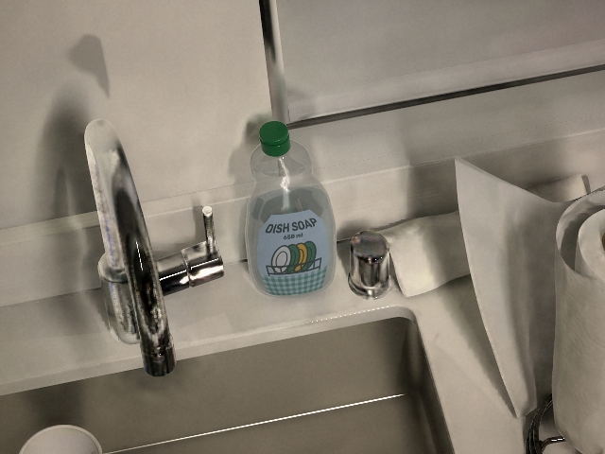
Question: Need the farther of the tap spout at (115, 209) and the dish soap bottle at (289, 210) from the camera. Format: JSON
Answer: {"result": "dish soap bottle"}

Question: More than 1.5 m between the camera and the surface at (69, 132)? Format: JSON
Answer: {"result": true}

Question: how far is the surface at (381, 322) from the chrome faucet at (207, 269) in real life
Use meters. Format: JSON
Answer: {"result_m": 0.20}

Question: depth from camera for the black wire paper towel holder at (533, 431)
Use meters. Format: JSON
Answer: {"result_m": 2.09}

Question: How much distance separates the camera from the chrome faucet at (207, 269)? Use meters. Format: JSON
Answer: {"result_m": 2.19}

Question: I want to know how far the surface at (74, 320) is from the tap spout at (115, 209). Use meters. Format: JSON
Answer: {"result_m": 0.41}

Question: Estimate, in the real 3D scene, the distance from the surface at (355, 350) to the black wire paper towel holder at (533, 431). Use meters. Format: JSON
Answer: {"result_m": 0.27}

